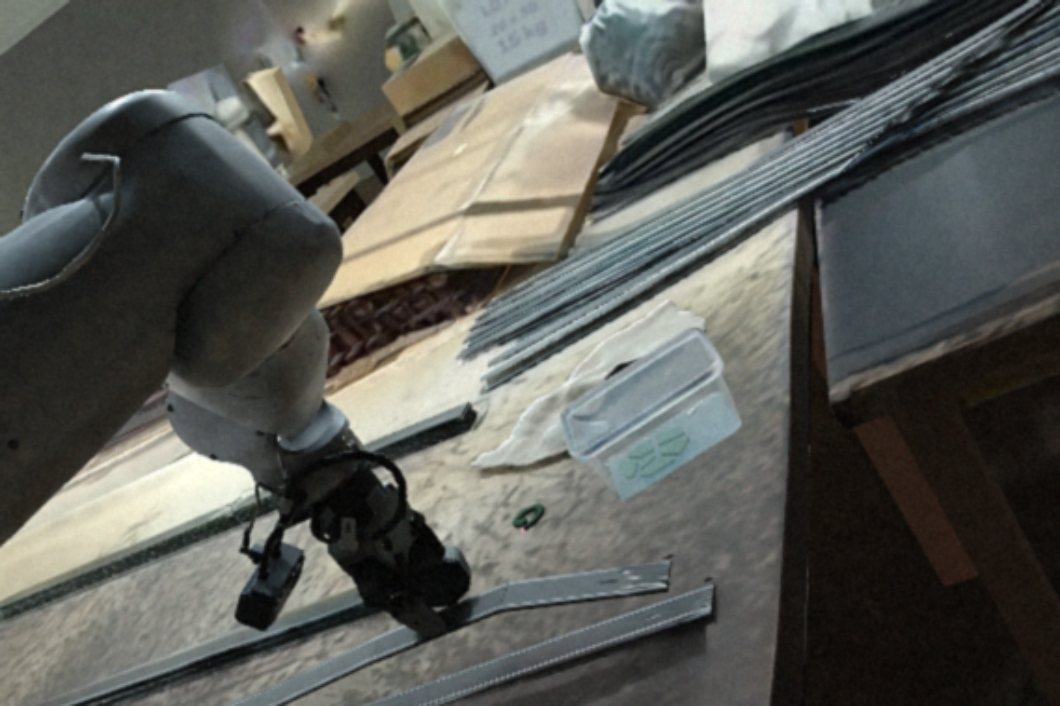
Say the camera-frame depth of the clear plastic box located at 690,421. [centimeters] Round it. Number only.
105
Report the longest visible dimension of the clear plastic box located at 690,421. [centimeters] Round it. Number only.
15
